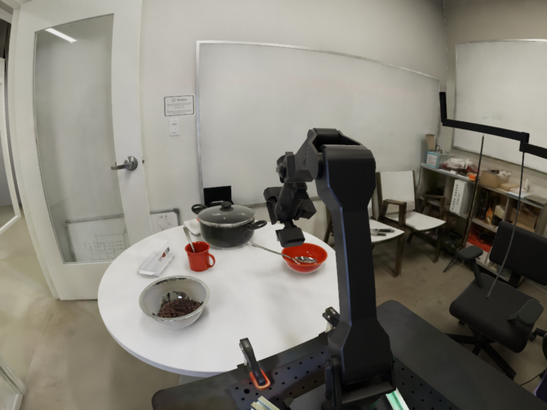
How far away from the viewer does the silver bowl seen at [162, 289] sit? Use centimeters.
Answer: 73.6
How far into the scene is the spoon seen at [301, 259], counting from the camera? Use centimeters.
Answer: 98.7
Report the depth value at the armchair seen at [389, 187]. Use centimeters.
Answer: 238.3
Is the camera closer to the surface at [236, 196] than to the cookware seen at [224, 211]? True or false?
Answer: false
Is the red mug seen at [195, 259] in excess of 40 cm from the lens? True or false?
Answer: true
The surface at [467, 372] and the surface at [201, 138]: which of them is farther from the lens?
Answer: surface at [201, 138]
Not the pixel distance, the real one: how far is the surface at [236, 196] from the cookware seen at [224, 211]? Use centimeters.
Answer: 92.5
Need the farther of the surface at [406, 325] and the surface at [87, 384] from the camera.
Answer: surface at [87, 384]
